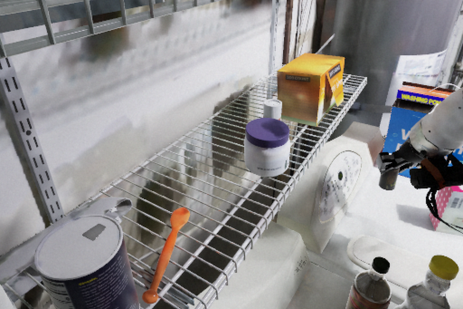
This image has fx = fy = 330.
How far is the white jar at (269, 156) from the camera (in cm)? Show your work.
Real size: about 8.9 cm
Edges: (244, 155), (289, 158)
Apparent size = sqrt((289 - 244)^2 + (158 - 155)^2) = 45 px
Distance from the camera = focal length * real size / apparent size = 330 * 8.9 / 45 = 65.3 cm
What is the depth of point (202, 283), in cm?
117.2
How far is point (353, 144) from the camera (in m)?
1.096
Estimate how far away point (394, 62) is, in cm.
128.8
